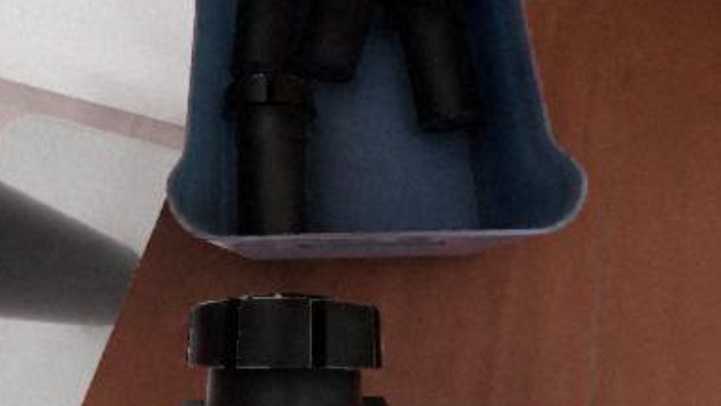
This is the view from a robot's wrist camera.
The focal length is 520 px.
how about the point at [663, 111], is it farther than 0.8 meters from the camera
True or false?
false
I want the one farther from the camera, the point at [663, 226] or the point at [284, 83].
point at [663, 226]
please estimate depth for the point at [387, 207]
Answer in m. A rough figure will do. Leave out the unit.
0.32
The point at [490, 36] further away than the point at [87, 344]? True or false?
false
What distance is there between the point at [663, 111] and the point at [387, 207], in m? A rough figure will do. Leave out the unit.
0.19
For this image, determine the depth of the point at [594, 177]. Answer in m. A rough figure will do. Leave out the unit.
0.34
